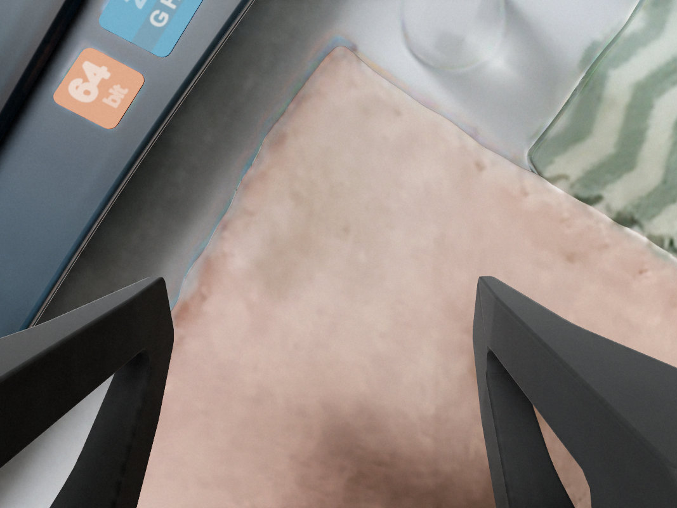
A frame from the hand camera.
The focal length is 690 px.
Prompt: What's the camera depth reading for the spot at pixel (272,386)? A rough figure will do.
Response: around 8 inches

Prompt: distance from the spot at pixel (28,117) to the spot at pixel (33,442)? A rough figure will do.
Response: around 4 inches

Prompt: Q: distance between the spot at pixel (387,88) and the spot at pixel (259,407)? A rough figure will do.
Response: around 4 inches

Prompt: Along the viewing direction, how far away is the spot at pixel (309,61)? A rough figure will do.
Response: around 8 inches

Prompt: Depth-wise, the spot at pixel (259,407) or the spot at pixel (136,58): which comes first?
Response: the spot at pixel (136,58)

